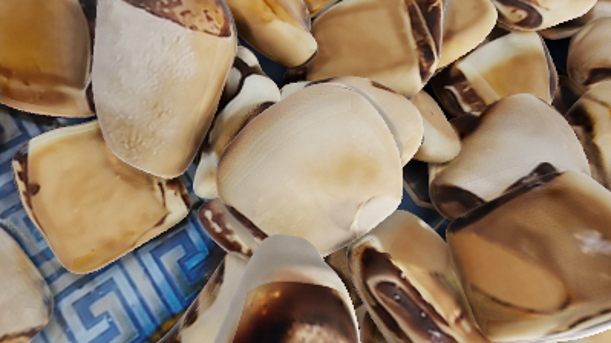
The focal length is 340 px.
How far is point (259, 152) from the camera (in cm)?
20.1
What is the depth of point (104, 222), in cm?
24.5
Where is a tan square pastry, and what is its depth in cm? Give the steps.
Position in the image: (101, 187)
Opposite edges: (62, 127), (134, 248)
Size in the image = sqrt((134 - 62)^2 + (248 - 127)^2) = 141 px
Physical size ≈ 11.2 cm
Distance = focal length * physical size / size in the image = 340 * 11.2 / 141 = 27.0 cm
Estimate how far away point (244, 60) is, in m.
0.250
